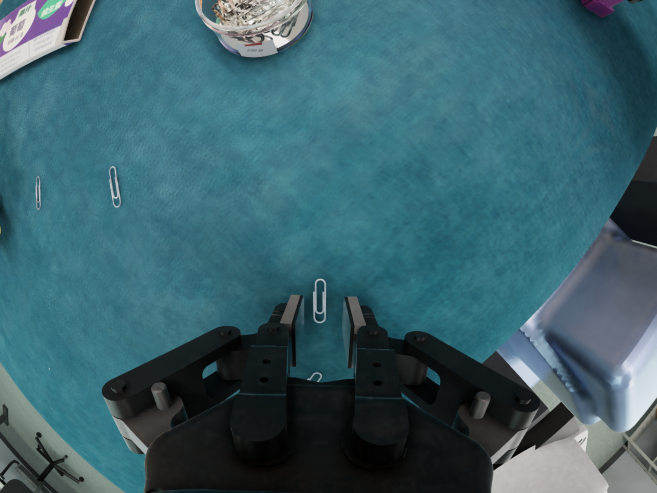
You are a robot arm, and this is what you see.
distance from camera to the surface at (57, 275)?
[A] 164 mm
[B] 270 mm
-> [A] 164 mm
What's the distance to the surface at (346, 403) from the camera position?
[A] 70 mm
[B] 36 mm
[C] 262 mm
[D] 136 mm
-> [A] 70 mm
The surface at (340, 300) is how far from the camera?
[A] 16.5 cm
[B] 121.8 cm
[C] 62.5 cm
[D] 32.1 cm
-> [A] 16.5 cm
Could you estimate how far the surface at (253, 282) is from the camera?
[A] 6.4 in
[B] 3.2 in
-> [A] 6.4 in
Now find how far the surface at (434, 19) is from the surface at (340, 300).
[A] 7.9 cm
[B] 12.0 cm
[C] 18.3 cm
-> [C] 18.3 cm
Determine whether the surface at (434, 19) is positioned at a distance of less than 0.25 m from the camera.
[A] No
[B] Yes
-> [B] Yes
